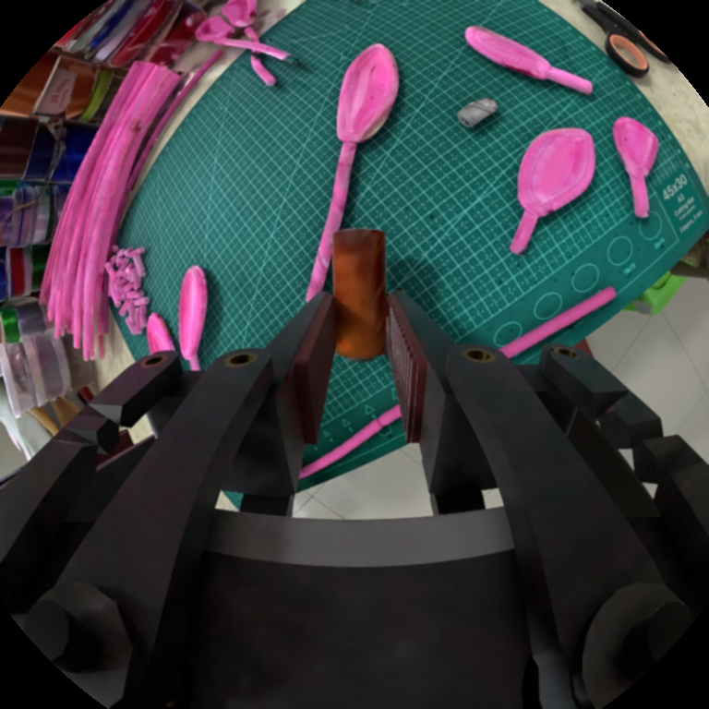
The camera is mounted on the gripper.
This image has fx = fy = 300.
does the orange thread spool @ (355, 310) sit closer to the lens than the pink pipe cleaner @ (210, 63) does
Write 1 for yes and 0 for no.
1
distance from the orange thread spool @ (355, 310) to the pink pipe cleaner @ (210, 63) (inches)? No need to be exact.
10 inches
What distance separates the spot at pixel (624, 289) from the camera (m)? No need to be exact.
Looks like 0.11 metres.
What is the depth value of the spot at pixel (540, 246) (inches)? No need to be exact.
That's 5 inches.
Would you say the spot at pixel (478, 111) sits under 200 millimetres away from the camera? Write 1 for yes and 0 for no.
1
